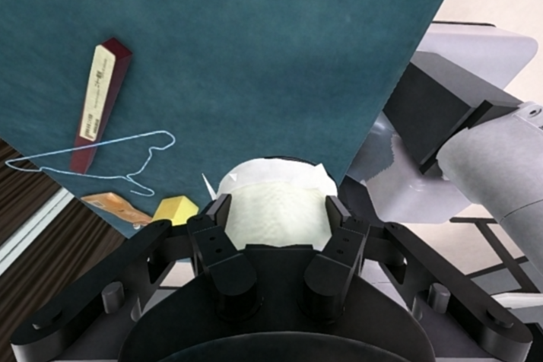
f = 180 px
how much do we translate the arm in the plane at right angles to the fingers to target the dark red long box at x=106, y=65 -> 8.7 inches left and 5.5 inches up, roughly.
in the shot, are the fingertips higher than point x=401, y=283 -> Yes.
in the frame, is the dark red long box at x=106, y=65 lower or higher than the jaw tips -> The dark red long box at x=106, y=65 is higher in the frame.
